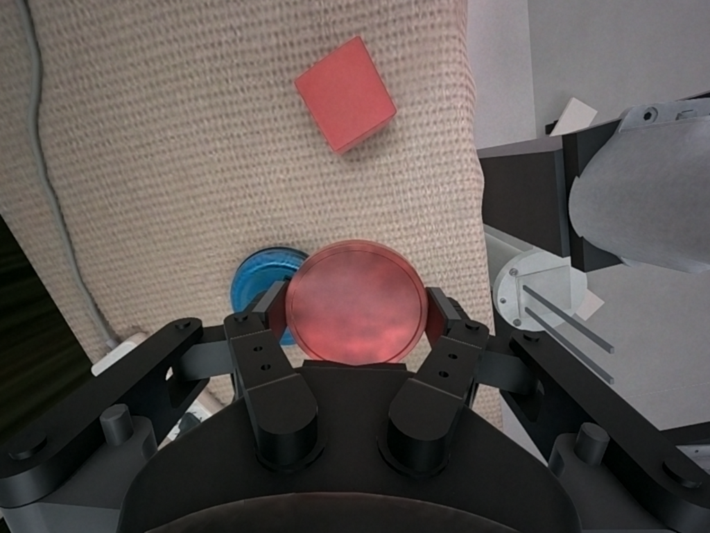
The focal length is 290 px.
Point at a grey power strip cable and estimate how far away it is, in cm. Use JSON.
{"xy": [32, 98], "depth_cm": 33.4}
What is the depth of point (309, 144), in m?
0.35
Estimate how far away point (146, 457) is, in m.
0.07
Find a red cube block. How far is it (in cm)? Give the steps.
Position in the image: (355, 92)
Endpoints: (312, 117), (379, 76)
Size in the image = sqrt((379 - 312)**2 + (117 - 76)**2) = 79 px
Actual size ~ 7.1 cm
Distance = focal length * actual size / size in the image = 290 * 7.1 / 79 = 26.1 cm
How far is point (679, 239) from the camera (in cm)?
25.0
